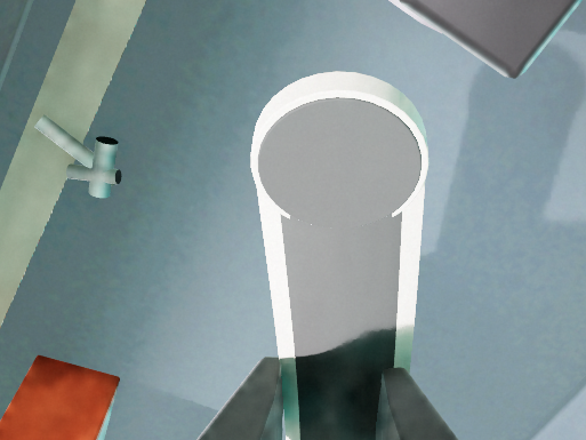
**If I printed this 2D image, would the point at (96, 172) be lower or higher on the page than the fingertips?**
higher

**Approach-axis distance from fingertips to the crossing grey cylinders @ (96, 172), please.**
46 mm

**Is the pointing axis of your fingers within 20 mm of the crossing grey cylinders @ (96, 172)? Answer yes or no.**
no

